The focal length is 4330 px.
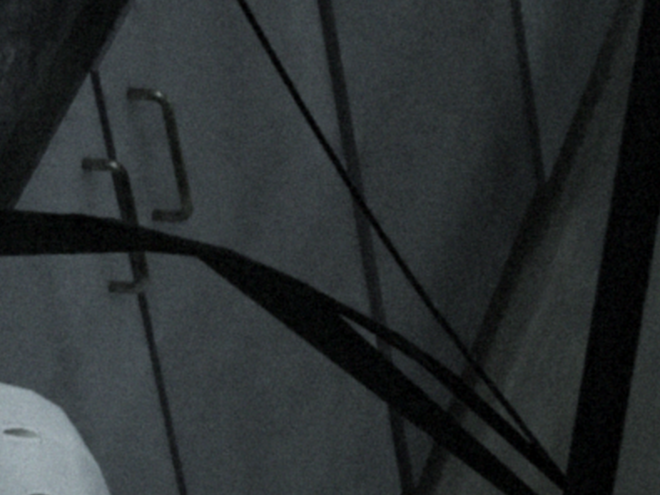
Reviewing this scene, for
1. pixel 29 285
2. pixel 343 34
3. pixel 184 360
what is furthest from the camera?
pixel 343 34

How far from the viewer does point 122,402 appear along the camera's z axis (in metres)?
2.917

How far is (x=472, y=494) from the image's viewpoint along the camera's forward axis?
3.689 m

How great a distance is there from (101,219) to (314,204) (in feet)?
4.163

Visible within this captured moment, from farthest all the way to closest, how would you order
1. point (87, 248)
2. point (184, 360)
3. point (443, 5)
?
point (443, 5)
point (184, 360)
point (87, 248)

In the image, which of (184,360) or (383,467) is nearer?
(184,360)

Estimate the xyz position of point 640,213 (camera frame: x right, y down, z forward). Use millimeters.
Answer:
(150, -17, 2094)

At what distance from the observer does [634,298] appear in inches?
83.06

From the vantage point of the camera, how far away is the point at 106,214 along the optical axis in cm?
286.7

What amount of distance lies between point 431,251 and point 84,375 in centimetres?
74.7

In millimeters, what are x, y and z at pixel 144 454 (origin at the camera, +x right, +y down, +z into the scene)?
(-127, 141, 2964)

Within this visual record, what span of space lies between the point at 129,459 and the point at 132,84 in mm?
256

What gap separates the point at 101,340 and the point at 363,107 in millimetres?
533

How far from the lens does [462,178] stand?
362.0 cm

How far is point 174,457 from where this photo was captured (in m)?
3.020

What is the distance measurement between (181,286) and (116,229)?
984mm

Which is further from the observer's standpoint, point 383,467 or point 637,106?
point 383,467

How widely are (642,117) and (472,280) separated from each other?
1.590 meters

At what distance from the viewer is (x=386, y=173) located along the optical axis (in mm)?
3414

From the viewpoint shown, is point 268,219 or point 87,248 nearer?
point 87,248

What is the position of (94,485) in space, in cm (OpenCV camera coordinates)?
(-10.3, 10.4, 189.9)

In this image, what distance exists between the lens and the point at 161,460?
2.997 m

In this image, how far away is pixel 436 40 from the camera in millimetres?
3526
